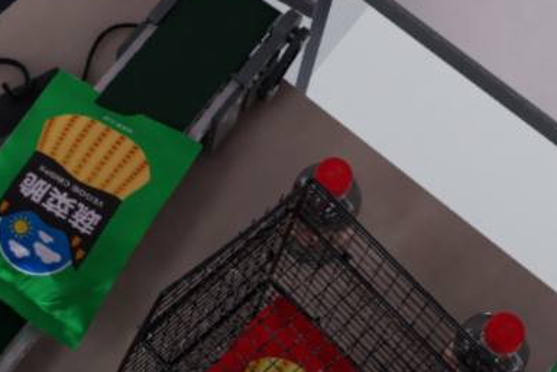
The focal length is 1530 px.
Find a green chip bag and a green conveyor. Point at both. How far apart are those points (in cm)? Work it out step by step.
Green chip bag: pixel (86, 158), depth ≈ 131.5 cm
Green conveyor: pixel (190, 78), depth ≈ 138.1 cm
Offset across the image ≈ 11.0 cm
Depth offset = 138.1 - 131.5 = 6.6 cm
Total distance = √(offset across the image² + depth offset²) = √(11.0² + 6.6²) = 12.8 cm
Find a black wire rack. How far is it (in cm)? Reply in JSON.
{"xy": [185, 348], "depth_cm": 111.8}
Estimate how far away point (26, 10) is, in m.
1.50
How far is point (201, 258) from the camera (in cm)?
137.4
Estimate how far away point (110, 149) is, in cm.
132.4
